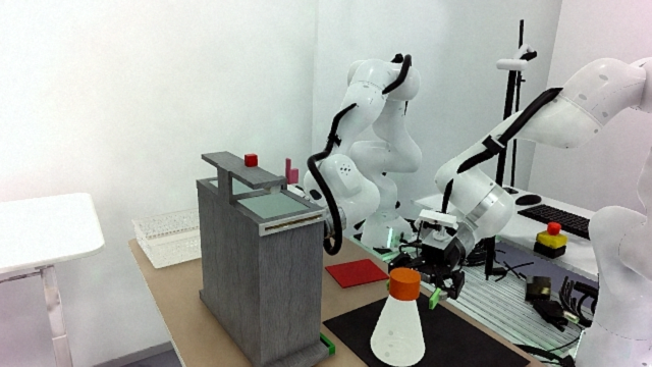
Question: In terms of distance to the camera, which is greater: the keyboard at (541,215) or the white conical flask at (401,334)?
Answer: the keyboard

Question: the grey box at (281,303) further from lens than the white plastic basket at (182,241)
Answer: no

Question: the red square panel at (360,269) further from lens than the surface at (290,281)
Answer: yes

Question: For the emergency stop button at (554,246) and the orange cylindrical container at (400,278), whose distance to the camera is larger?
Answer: the emergency stop button

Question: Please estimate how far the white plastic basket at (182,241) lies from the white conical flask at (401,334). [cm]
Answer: about 64.8 cm

